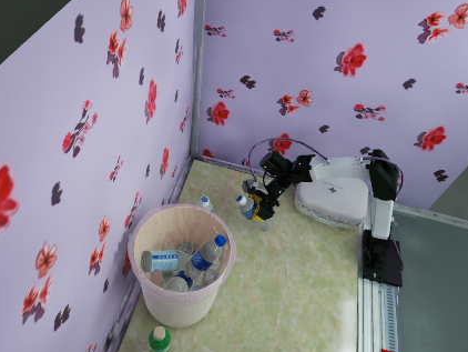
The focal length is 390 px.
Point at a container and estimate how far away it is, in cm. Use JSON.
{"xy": [148, 237], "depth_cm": 108.6}
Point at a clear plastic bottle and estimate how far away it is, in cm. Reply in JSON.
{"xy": [248, 211], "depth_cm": 128.8}
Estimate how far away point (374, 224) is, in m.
1.248
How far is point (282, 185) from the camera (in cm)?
127.7
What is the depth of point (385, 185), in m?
1.090
